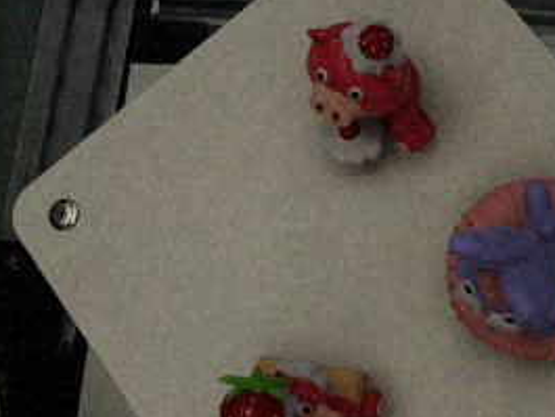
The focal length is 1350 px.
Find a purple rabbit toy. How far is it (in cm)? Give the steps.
Position in the image: (535, 265)
Edge pixels: (539, 176), (539, 359)
Size in the image = 359 - 176 = 183 px
Actual size ≈ 6.2 cm
Distance = focal length · actual size / size in the image = 1350 · 6.2 / 183 = 45.7 cm
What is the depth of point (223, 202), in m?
0.507
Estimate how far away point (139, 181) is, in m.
0.518
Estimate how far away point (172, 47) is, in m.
0.931
